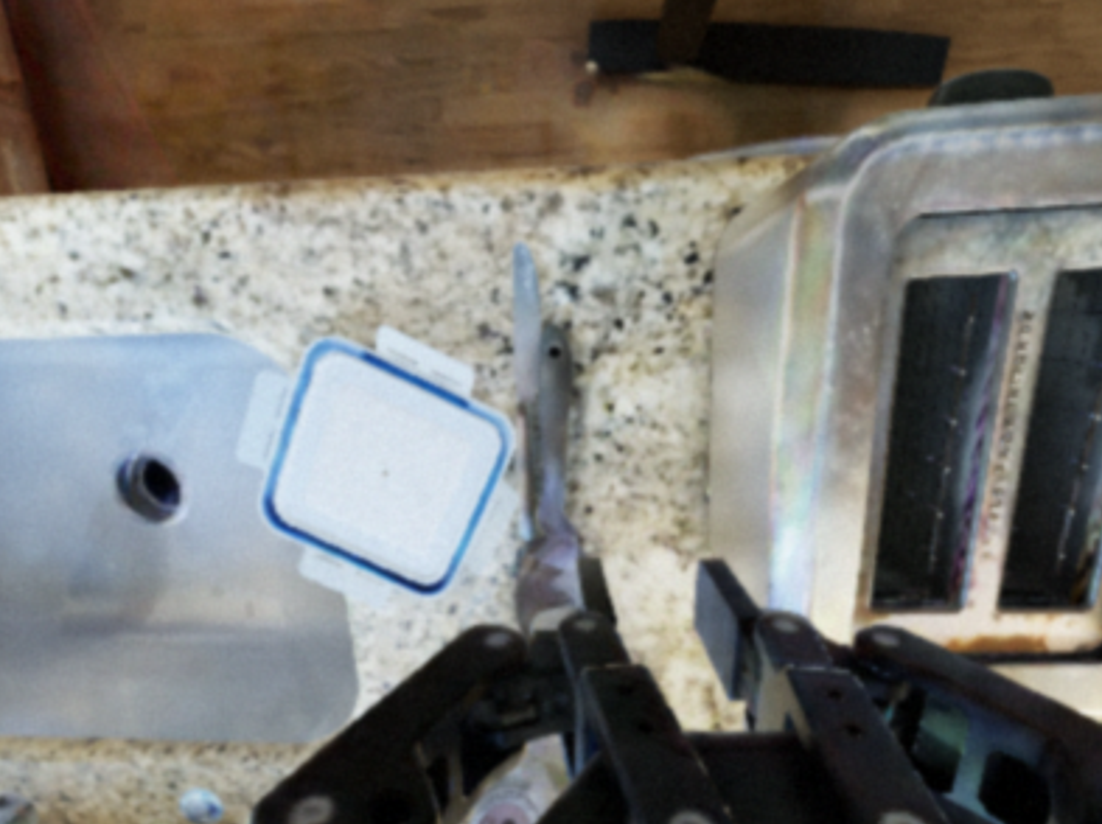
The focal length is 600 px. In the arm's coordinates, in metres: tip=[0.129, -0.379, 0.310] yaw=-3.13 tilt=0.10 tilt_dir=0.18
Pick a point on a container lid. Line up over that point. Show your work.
Container lid: pixel (405, 522)
Where the gripper would land: (621, 417)
Error right in the picture ≈ -0.170 m
Error up in the picture ≈ -0.089 m
Picture right, in the arm's axes = (cos(yaw), sin(yaw)) = (cos(-3.13), sin(-3.13)) = (-1.000, -0.012)
Picture up, in the arm's axes = (-sin(yaw), cos(yaw)) = (0.012, -1.000)
Move = error right × picture right + error up × picture up = -0.170 × (-1.000, -0.012) + (-0.089) × (0.012, -1.000) = (0.169, 0.091) m
Target = tip + move = (0.129, -0.379) + (0.169, 0.091) = (0.298, -0.288) m
Length of the move = √(0.169² + 0.091²) = 0.192 m
Lined up before moving (within 0.02 m)? 0.192 ≥ 0.02, so no
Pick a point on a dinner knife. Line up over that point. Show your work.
Dinner knife: pixel (525, 475)
Where the gripper would land: (621, 417)
Error right in the picture ≈ -0.072 m
Error up in the picture ≈ -0.045 m
Picture right, in the arm's axes = (cos(yaw), sin(yaw)) = (cos(-3.13), sin(-3.13)) = (-1.000, -0.012)
Picture up, in the arm's axes = (-sin(yaw), cos(yaw)) = (0.012, -1.000)
Move = error right × picture right + error up × picture up = -0.072 × (-1.000, -0.012) + (-0.045) × (0.012, -1.000) = (0.071, 0.046) m
Target = tip + move = (0.129, -0.379) + (0.071, 0.046) = (0.200, -0.333) m
Length of the move = √(0.071² + 0.046²) = 0.085 m
Lined up before moving (within 0.02 m)? 0.085 ≥ 0.02, so no
